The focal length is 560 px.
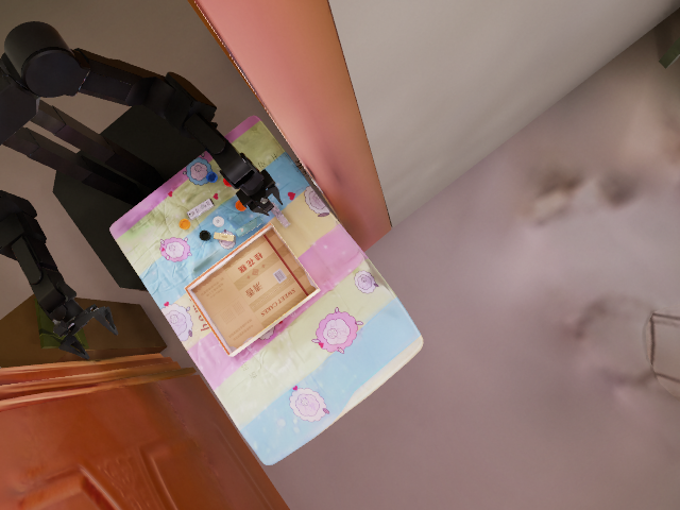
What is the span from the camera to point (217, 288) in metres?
1.558

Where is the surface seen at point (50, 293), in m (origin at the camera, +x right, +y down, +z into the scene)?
(-0.739, 0.099, 1.423)

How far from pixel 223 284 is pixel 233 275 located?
0.118 ft

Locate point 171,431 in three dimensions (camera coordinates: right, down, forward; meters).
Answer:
(-0.516, 0.542, 1.709)

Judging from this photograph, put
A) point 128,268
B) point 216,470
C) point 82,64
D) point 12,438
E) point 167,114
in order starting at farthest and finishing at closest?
point 128,268
point 216,470
point 167,114
point 82,64
point 12,438

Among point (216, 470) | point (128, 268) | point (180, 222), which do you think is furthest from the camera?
point (128, 268)

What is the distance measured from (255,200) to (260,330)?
36.3 centimetres

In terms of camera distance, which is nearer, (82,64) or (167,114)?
(82,64)

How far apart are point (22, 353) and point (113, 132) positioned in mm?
924

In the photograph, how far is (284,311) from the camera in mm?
1520

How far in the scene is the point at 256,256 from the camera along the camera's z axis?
61.16 inches

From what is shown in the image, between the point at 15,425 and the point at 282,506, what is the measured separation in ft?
3.778

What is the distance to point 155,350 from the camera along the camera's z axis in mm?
2186

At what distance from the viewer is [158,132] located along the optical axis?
2.135 m

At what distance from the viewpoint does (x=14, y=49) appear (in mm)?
1153

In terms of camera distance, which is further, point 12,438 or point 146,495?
point 146,495

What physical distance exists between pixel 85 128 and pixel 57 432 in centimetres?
89.0

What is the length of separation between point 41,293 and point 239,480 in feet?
2.986

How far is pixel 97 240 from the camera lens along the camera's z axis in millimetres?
2109

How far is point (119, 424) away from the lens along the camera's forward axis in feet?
4.890

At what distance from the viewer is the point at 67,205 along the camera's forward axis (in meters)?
2.148

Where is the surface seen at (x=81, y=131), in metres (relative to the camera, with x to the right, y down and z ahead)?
(-0.742, -0.355, 1.600)

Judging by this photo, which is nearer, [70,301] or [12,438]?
[12,438]
